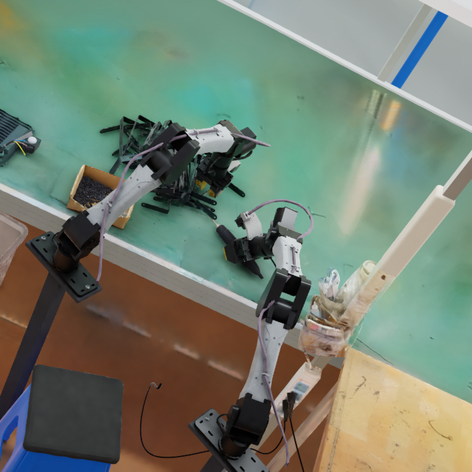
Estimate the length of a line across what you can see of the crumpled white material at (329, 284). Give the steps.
True size ≈ 8.3 cm
Opposite edges: (328, 268), (330, 300)
Size in pixels = √((330 - 328)² + (300 - 268)²) = 32 px
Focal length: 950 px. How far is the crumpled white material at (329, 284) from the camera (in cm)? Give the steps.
Depth = focal length × true size / size in pixels = 950 × 8.3 / 32 = 246.4 cm
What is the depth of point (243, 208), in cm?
278.6
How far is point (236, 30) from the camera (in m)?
3.375
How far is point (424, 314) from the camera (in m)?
2.786
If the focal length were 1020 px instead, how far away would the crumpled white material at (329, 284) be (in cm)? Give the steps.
Depth = focal length × true size / size in pixels = 1020 × 8.3 / 32 = 264.6 cm
